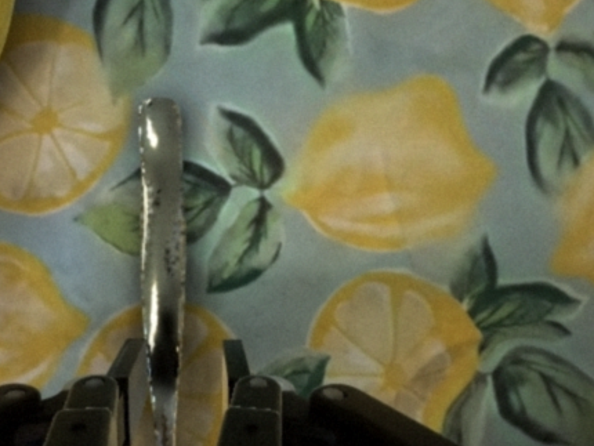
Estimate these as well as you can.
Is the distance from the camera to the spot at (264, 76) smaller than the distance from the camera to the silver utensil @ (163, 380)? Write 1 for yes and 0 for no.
0
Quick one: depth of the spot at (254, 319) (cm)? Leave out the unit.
18.1
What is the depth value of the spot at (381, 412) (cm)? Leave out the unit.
10.4
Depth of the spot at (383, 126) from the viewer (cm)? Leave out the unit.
20.4
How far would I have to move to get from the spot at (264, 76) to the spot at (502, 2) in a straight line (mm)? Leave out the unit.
105
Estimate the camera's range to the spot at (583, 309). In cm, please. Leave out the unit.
21.3
